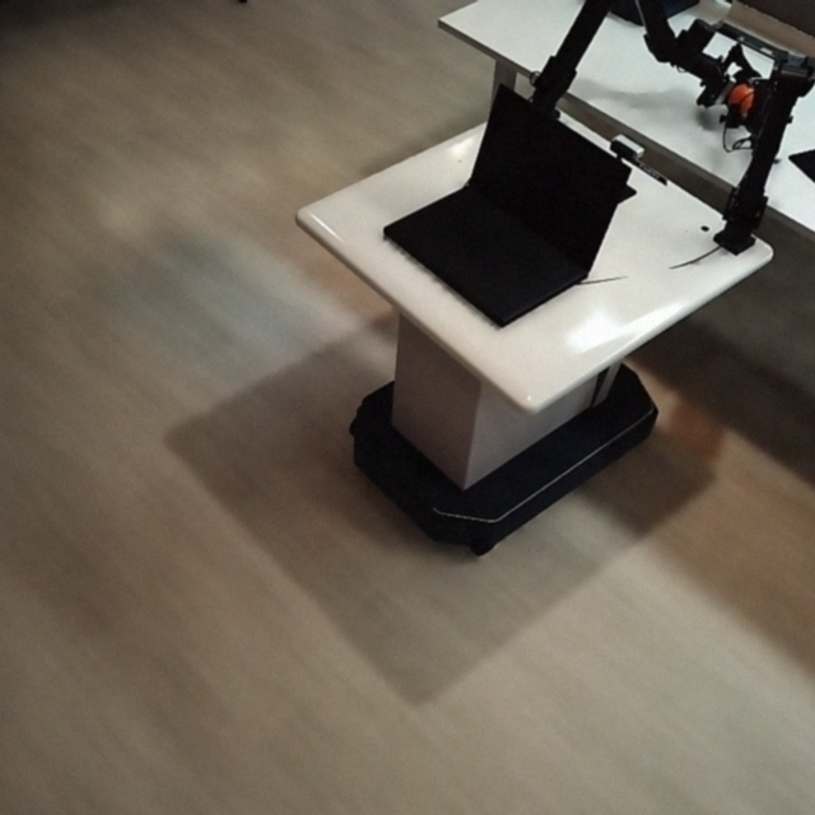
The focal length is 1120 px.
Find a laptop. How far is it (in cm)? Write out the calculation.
Position in the image: (532, 159)
Edges: (454, 290), (580, 134)
Span in pixels = sqrt((580 - 454)^2 + (290 - 134)^2) = 201 px
Actual span: about 41.2 cm
Depth = focal length * actual span / span in pixels = 1120 * 41.2 / 201 = 229.6 cm
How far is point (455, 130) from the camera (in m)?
4.07
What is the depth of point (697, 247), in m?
2.49
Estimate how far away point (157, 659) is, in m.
2.58
